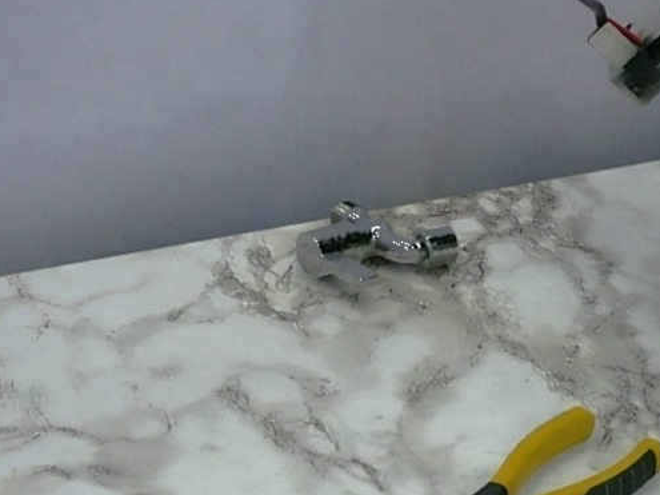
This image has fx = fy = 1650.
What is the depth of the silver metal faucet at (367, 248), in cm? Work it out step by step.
Actual span: about 7.9 cm
Edge pixels: (301, 232), (436, 265)
Span in the image = sqrt((436 - 301)^2 + (265 - 232)^2) = 139 px
Depth = focal length * actual span / span in the image = 1650 * 7.9 / 139 = 93.8 cm
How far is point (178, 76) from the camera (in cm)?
98.7
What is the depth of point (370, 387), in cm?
84.5
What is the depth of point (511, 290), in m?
0.935
